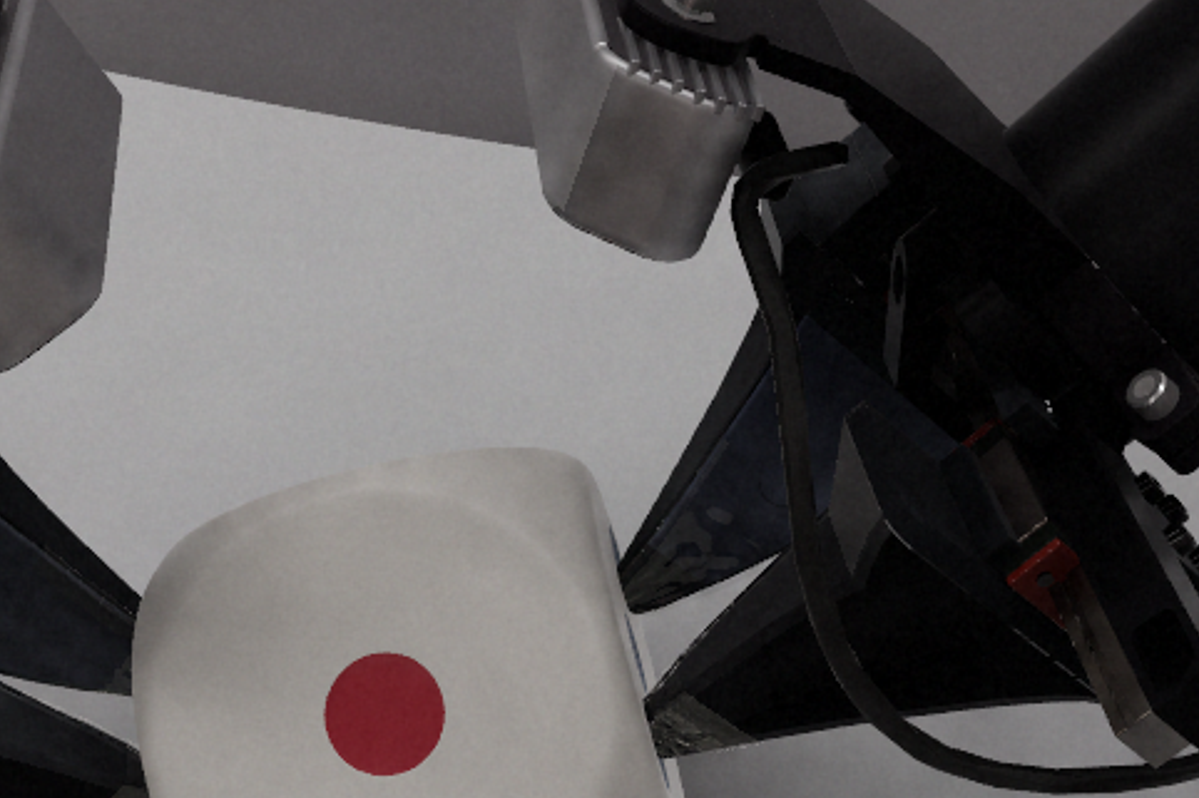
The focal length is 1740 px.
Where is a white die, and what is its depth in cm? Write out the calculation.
Location: (453, 737)
Edges: (146, 783), (646, 647)
Span in the image = √((646 − 146)² + (783 − 647)²) = 518 px
True span ≈ 8.6 cm
Distance from the camera = focal length × true span / span in the image = 1740 × 8.6 / 518 = 28.9 cm
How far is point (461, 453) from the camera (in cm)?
29.6
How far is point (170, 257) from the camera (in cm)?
51.4
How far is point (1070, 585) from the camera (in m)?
0.243
